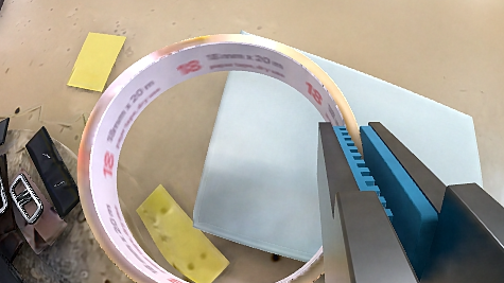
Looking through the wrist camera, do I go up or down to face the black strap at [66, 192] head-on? down
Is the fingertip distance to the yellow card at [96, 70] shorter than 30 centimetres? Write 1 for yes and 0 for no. 1
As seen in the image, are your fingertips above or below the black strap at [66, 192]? above
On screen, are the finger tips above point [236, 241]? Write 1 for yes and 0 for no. 1
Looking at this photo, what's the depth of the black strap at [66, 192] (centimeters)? 15.2
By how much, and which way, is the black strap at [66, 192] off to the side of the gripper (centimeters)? left: 15.1
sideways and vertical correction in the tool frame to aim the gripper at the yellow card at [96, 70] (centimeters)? left: 16.8; up: 1.1
